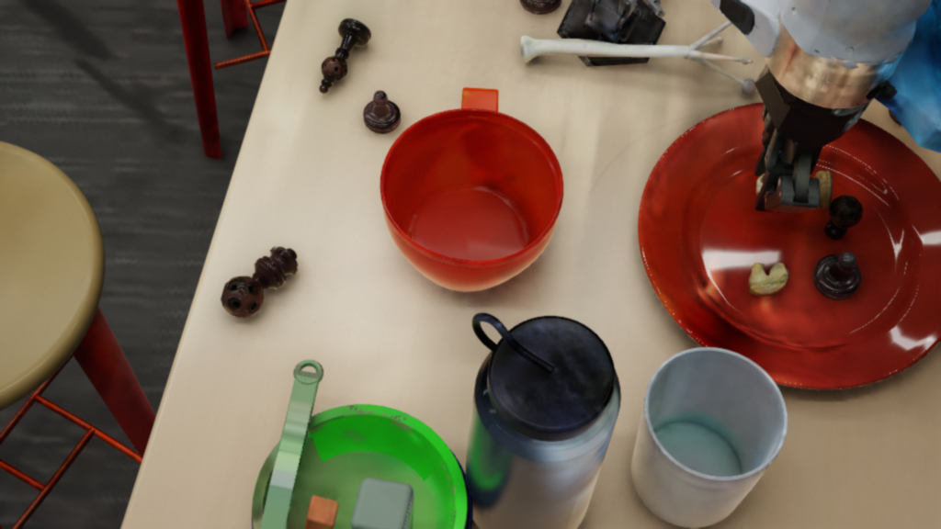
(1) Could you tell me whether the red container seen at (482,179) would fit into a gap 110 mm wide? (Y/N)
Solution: N.
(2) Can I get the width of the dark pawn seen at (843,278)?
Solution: Approx. 37 mm.
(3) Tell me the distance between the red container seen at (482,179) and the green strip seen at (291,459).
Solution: Approx. 302 mm.
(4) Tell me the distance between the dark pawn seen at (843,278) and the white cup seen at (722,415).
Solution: Approx. 161 mm.
